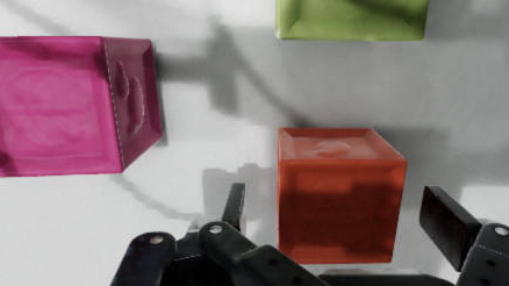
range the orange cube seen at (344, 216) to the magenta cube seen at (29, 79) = 13.7cm
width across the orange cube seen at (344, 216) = 5.4cm
